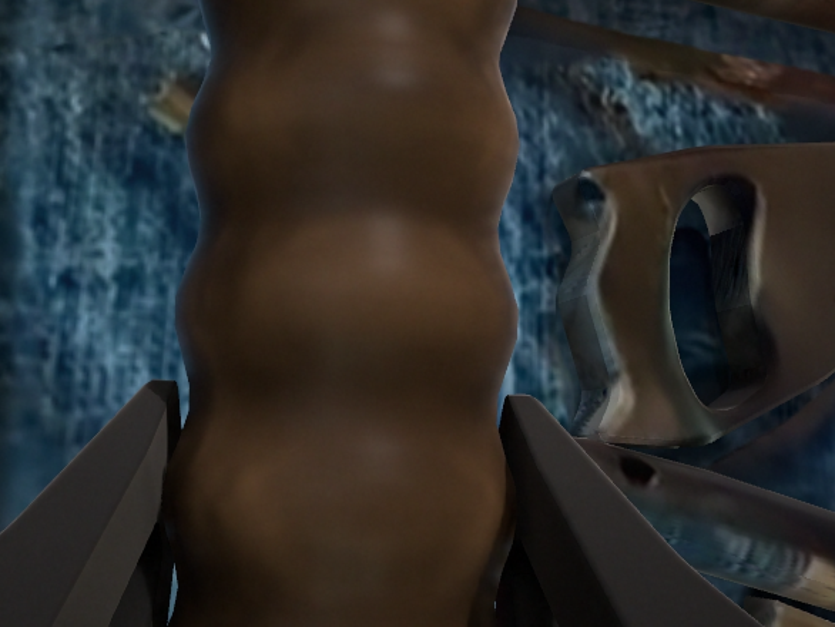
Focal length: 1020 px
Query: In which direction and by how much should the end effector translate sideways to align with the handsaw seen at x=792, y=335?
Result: 154 mm to the right.
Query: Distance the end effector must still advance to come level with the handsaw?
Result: ~193 mm.
